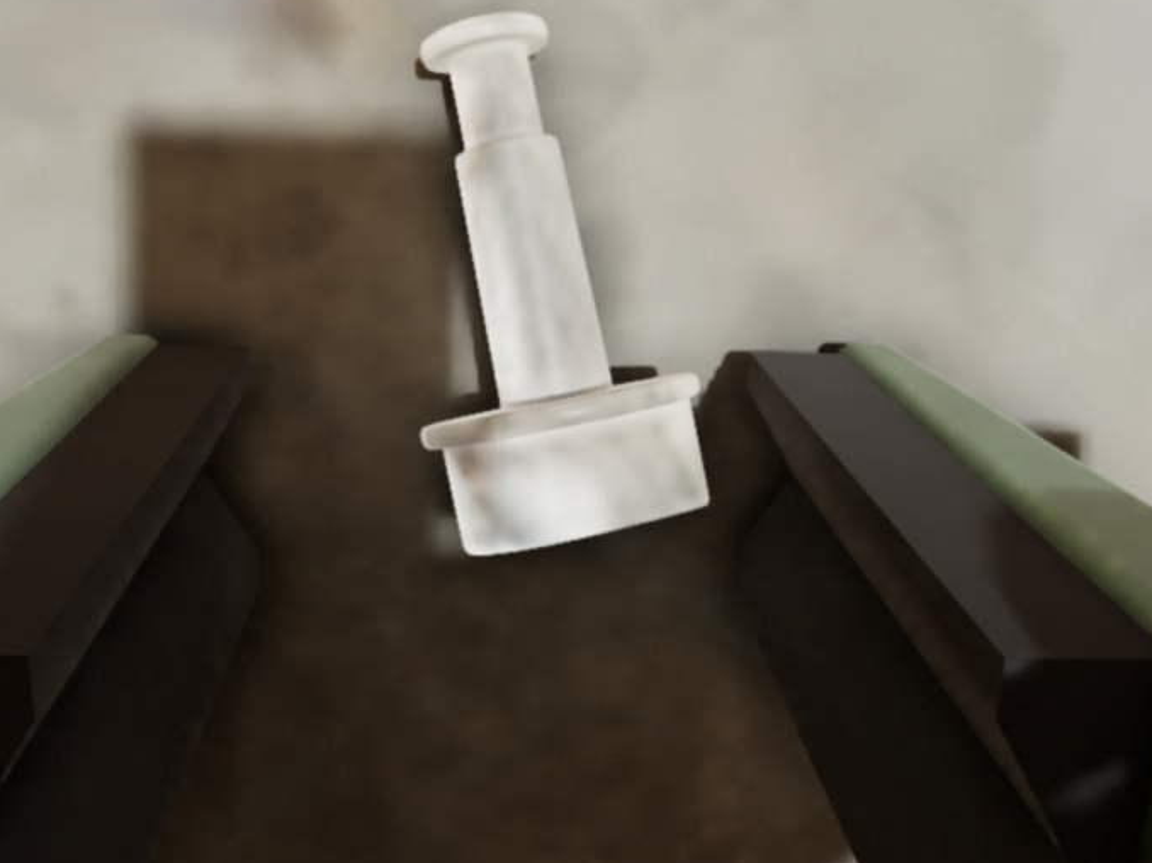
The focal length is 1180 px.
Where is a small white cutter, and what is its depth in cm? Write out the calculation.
Position in the image: (564, 445)
Opposite edges: (462, 20), (591, 535)
Apparent size = √((591 - 462)² + (535 - 20)²) = 531 px
Physical size ≈ 3.9 cm
Depth = focal length × physical size / apparent size = 1180 × 3.9 / 531 = 8.7 cm
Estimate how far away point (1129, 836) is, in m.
0.05
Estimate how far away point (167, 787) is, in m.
0.07
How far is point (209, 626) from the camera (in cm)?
8.6
